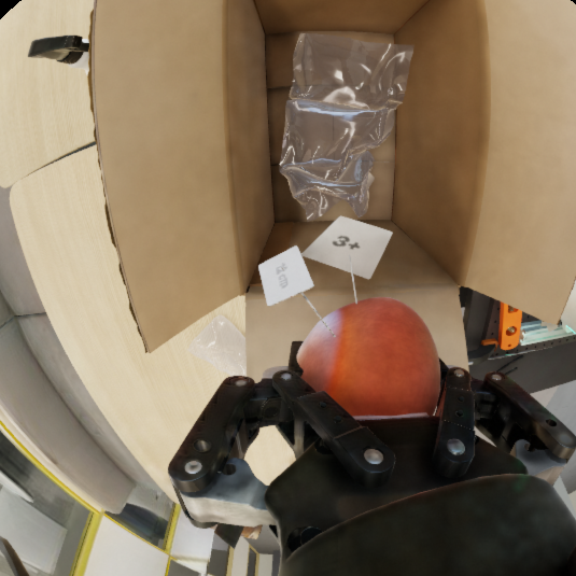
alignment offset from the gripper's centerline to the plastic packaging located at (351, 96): 32 millimeters right, 258 millimeters up
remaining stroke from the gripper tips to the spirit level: 216 millimeters
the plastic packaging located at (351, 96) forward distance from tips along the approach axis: 247 millimeters
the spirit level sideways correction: 308 millimeters right
